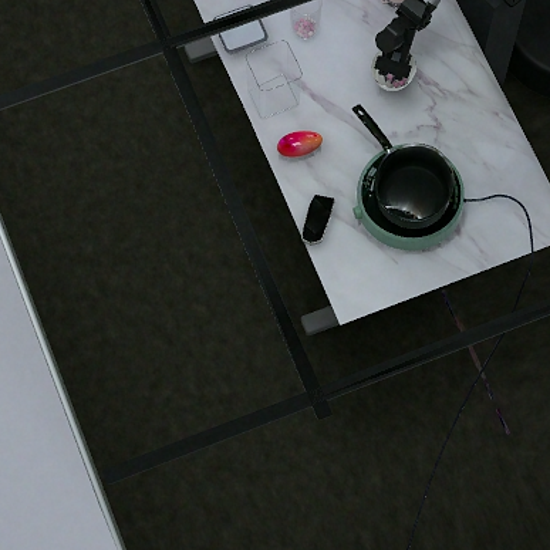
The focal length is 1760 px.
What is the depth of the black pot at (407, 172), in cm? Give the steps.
Actual size ≈ 16.9 cm
Opposite edges: (376, 169), (440, 152)
Size in the image = √((440 − 376)² + (169 − 152)²) = 66 px
Depth = focal length × actual size ÷ size in the image = 1760 × 16.9 ÷ 66 = 450.7 cm
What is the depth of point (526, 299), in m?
5.214
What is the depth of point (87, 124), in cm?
541.1
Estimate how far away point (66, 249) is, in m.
5.264
